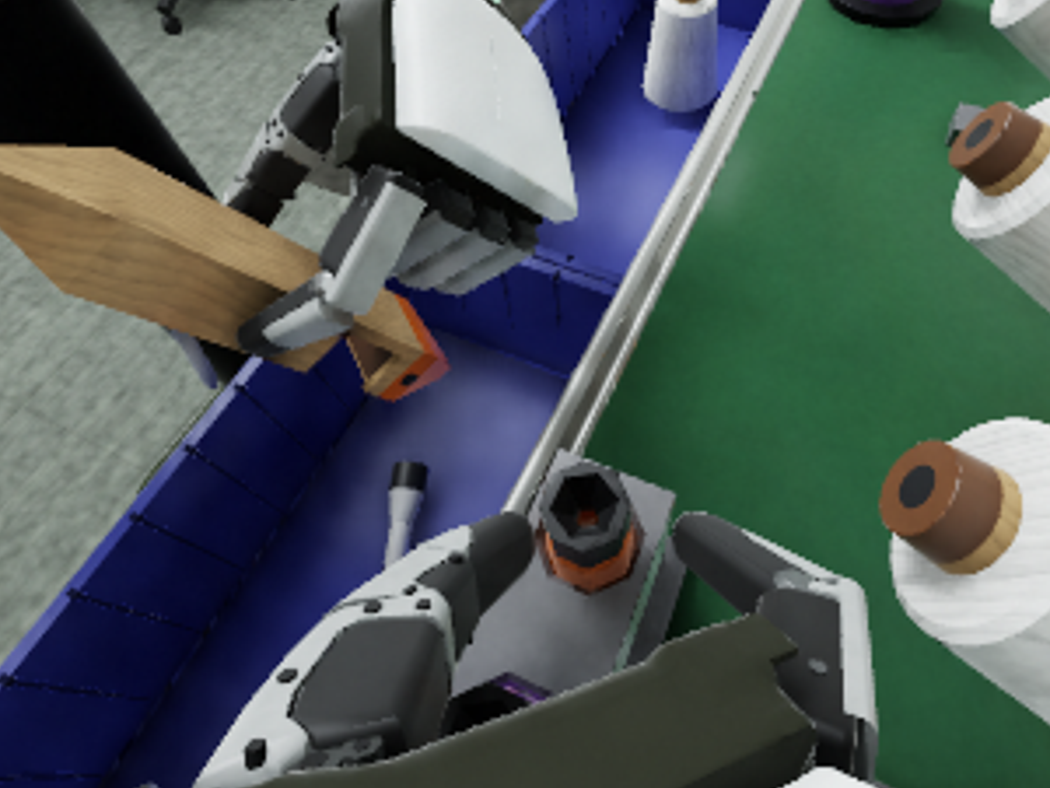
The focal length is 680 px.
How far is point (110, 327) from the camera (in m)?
1.495
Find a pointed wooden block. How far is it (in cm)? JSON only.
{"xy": [120, 211], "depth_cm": 20.8}
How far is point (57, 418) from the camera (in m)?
1.377
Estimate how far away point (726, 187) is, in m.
0.406
